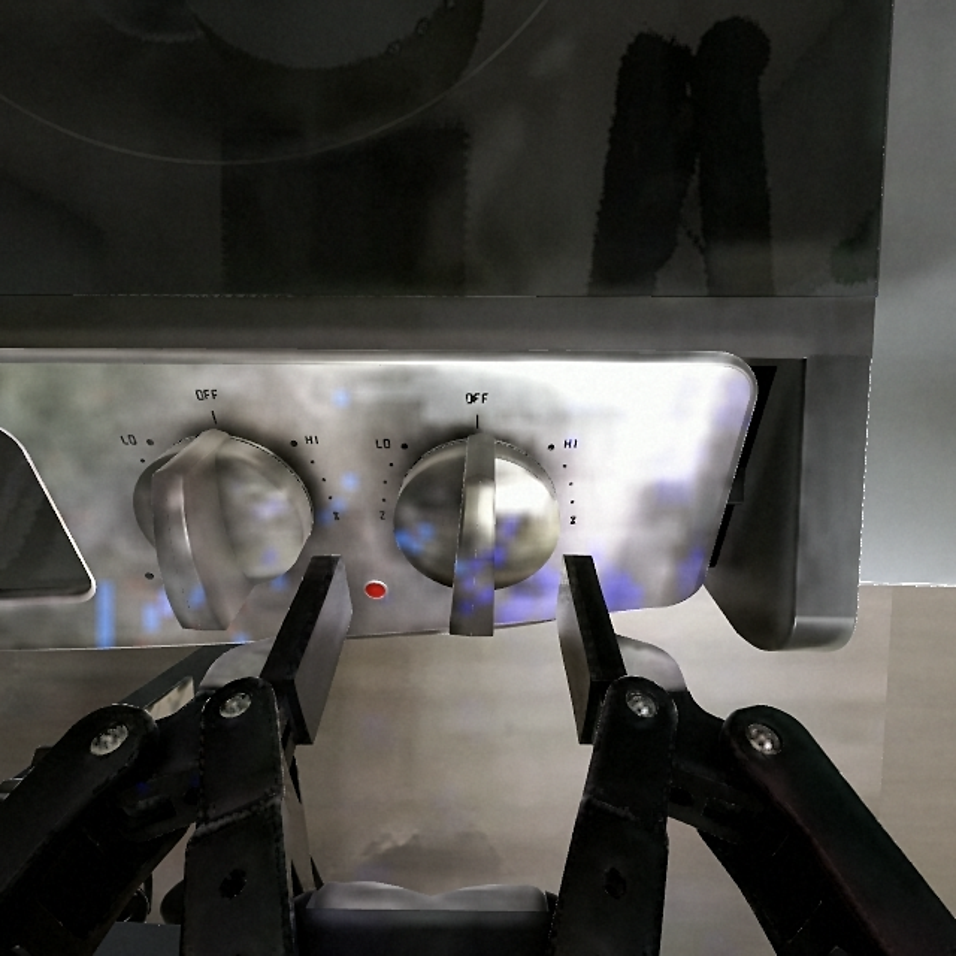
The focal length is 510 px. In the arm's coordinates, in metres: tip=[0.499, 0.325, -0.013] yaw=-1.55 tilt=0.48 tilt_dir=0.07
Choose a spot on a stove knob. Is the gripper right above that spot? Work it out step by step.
Stove knob: pixel (193, 504)
Spot straight below the gripper: (455, 567)
Error right in the image ≈ -0.068 m
Error up in the image ≈ 0.019 m
Image right, in the arm's axes = (cos(yaw), sin(yaw)) = (cos(-1.55), sin(-1.55)) = (0.021, -1.000)
Image up, in the arm's axes = (-sin(yaw), cos(yaw)) = (1.000, 0.021)
Move = error right × image right + error up × image up = -0.068 × (0.021, -1.000) + 0.019 × (1.000, 0.021) = (0.018, 0.068) m
New position = tip + move = (0.499, 0.325) + (0.018, 0.068) = (0.517, 0.393) m
Length of the move = √(0.018² + 0.068²) = 0.070 m
Lined up (within 0.02 m)? 0.070 ≥ 0.02, so no
